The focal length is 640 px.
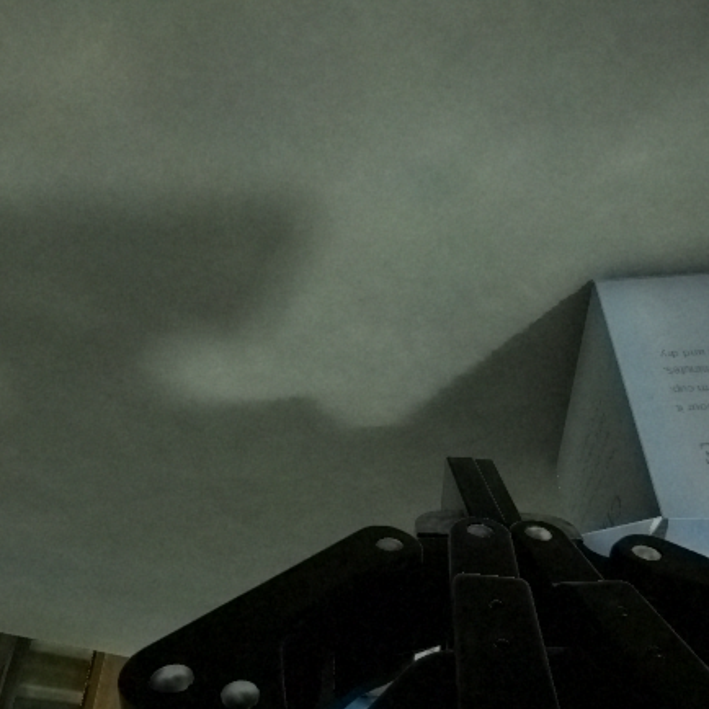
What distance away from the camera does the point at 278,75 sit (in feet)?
0.515

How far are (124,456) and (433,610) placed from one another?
242 millimetres

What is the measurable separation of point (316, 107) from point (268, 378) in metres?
0.121

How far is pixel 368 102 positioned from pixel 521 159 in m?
0.043

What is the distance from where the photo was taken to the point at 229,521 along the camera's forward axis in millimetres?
387

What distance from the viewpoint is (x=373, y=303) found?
0.220 metres

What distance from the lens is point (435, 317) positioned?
0.225 m

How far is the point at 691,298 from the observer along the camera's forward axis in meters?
0.197

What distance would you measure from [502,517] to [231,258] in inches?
4.71

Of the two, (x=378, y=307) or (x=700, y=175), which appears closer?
(x=700, y=175)

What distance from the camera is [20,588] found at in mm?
530

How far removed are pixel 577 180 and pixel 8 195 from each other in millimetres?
160

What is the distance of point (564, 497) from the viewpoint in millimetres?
285

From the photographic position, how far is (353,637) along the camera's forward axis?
0.403 ft

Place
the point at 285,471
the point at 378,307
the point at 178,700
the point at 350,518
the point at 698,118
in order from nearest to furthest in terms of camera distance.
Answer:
the point at 178,700, the point at 698,118, the point at 378,307, the point at 285,471, the point at 350,518

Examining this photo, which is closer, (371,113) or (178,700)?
(178,700)

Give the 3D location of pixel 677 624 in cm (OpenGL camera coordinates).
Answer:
(6.2, -5.2, -12.0)

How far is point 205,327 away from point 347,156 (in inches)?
3.53

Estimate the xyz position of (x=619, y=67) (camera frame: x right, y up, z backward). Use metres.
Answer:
(0.060, 0.064, -0.154)

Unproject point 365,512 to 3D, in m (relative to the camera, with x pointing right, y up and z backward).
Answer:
(0.006, -0.093, -0.367)

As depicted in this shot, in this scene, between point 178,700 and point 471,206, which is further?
point 471,206

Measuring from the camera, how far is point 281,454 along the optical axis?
312 mm

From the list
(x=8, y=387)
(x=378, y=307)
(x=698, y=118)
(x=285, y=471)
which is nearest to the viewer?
(x=698, y=118)
